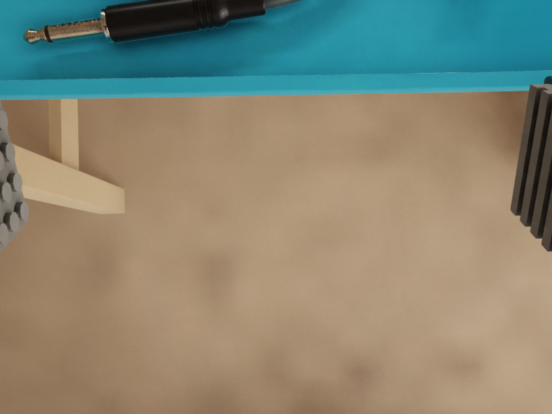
Input: From this vantage point, how far off is pixel 399,49? (Unit: inches) A rough figure will do. Don't use digits.
Output: Eight inches
Input: How much distance separates the camera from pixel 341,93? (Unit: inches) A rough figure will do. Don't use digits.
Output: Eight inches
Input: Let me know the depth of the audio jack plug seen at 54,36. (Unit: inches) A rough figure will do. Don't use digits.
Output: Eight inches
